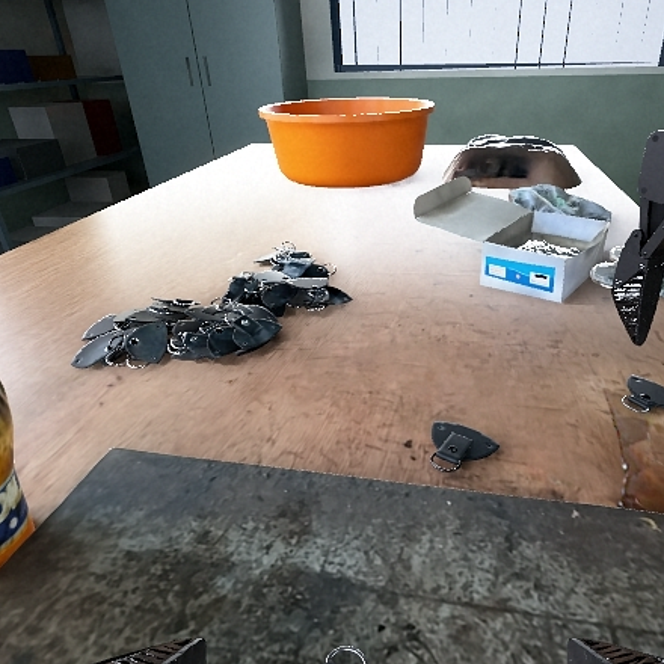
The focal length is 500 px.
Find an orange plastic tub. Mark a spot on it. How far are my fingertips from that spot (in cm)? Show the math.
Where the fingertips would meet: at (386, 621), depth ≈ 14.8 cm
Orange plastic tub: at (393, 139), depth ≈ 100.8 cm
Forward = object depth − fingertip depth = 100.8 − 14.8 = 86.0 cm
Right of the fingertips ≈ 1.4 cm
Down from the fingertips ≈ -44.2 cm
Total distance = √(forward² + right² + down²) = √(86.0² + 1.4² + (-44.2)²) = 96.7 cm
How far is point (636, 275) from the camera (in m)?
0.384
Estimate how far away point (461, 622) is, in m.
0.238
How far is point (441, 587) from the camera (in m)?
0.253
